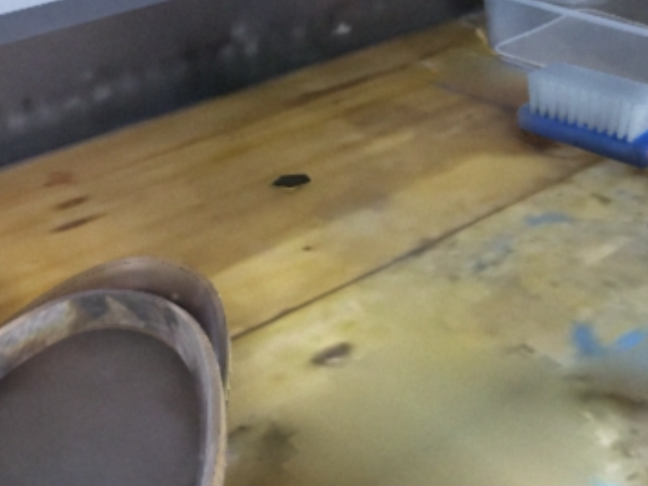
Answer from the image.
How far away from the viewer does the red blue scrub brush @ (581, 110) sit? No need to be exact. Roughly 0.50m
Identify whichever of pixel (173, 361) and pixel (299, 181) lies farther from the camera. Pixel (299, 181)
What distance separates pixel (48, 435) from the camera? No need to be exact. Roughly 0.29m
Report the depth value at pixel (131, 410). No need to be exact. Roughly 0.30m
